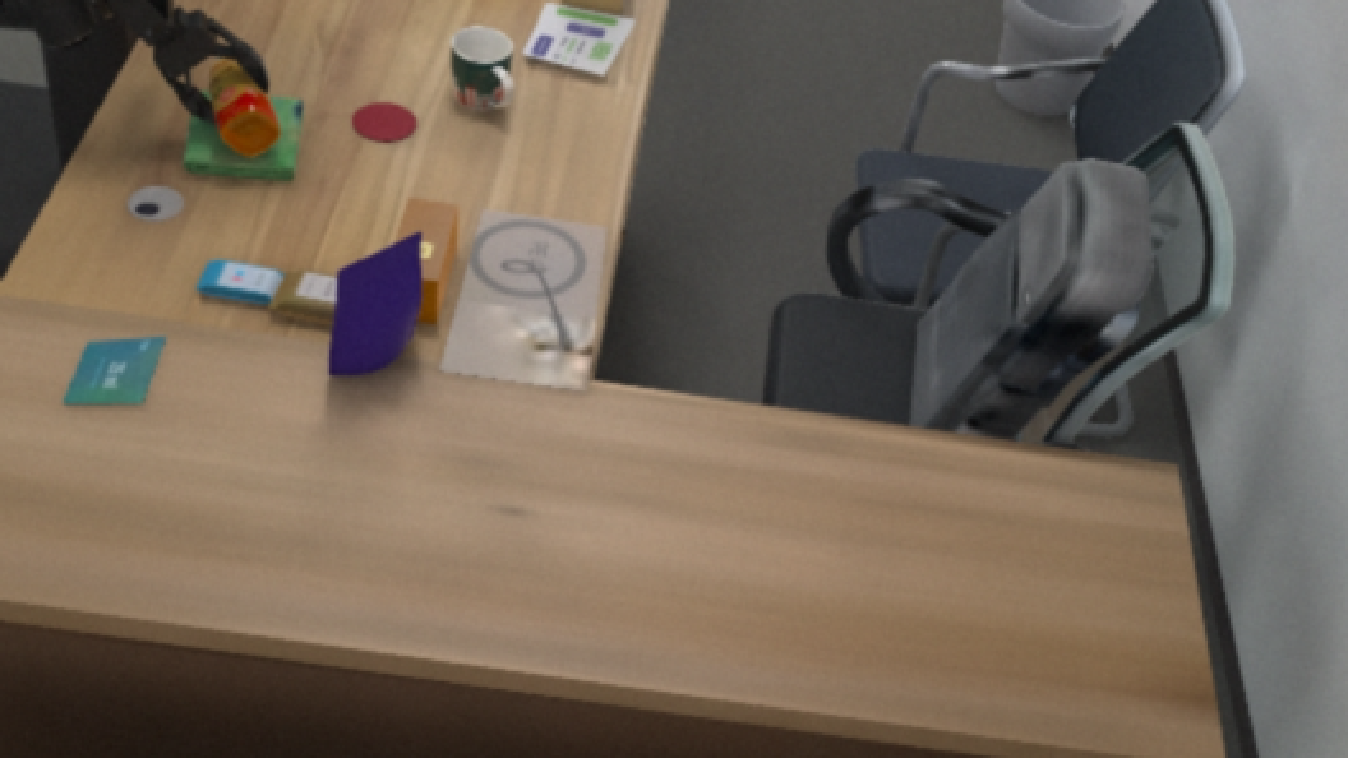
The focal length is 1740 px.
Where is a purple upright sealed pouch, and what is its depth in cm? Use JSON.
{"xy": [374, 322], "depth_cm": 215.6}
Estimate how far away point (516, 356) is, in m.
2.268
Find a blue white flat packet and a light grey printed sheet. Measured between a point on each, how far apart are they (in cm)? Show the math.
Blue white flat packet: at (246, 279), depth ≈ 225.6 cm
Light grey printed sheet: at (555, 276), depth ≈ 239.1 cm
Gap across the image ≈ 38.0 cm
Depth gap = 239.1 − 225.6 = 13.5 cm
Straight-line distance = √(gap across the image² + depth gap²) = √(38.0² + 13.5²) = 40.3 cm
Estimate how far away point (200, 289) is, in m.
2.241
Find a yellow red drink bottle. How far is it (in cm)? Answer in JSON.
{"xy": [233, 100], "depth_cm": 237.1}
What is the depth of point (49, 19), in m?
2.240
